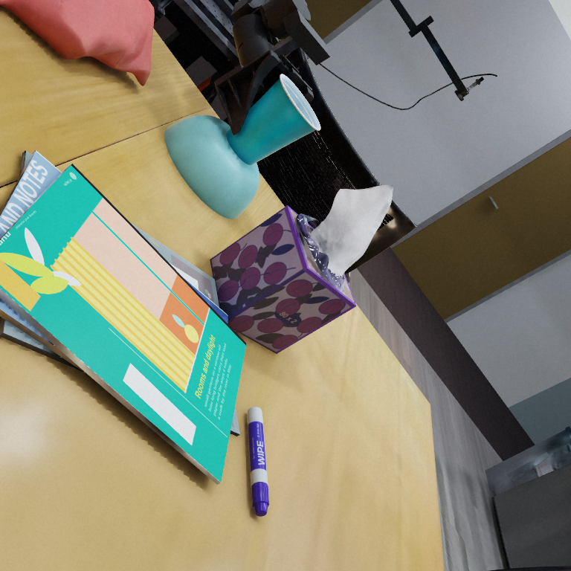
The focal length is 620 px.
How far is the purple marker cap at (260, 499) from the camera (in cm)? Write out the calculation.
Real span ~ 3.1 cm
Edges: (259, 482), (261, 516)
Span in pixels = sqrt((261 - 259)**2 + (516 - 482)**2) = 34 px
Depth = focal length * real span / span in pixels = 620 * 3.1 / 34 = 56.5 cm
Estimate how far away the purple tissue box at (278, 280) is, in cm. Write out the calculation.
Real span ~ 15.2 cm
Edges: (249, 232), (310, 333)
Span in pixels = sqrt((310 - 249)**2 + (333 - 232)**2) = 118 px
Depth = focal length * real span / span in pixels = 620 * 15.2 / 118 = 79.9 cm
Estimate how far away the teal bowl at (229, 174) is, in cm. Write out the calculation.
Real span ~ 15.8 cm
Edges: (182, 119), (246, 208)
Span in pixels = sqrt((246 - 182)**2 + (208 - 119)**2) = 110 px
Depth = focal length * real span / span in pixels = 620 * 15.8 / 110 = 89.1 cm
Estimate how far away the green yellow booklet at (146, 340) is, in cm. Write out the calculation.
Real span ~ 27.5 cm
Edges: (21, 215), (231, 425)
Span in pixels = sqrt((231 - 21)**2 + (425 - 215)**2) = 297 px
Depth = focal length * real span / span in pixels = 620 * 27.5 / 297 = 57.4 cm
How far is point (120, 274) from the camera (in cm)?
59.2
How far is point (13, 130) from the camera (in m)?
0.610
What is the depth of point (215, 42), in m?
1.310
